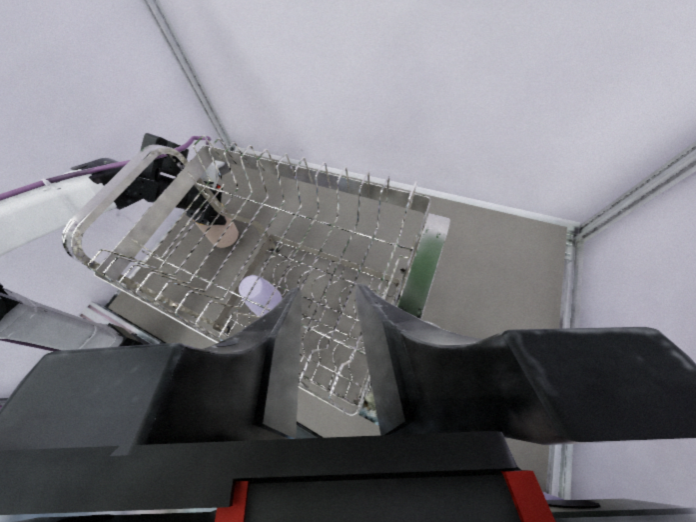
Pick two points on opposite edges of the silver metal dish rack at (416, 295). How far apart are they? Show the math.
True size ≈ 25.8 cm
Edges: (213, 341), (308, 167)
Apparent size = sqrt((308 - 213)^2 + (341 - 167)^2) = 198 px
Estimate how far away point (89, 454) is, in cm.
2.5
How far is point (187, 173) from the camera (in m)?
0.384
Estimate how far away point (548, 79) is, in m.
0.447
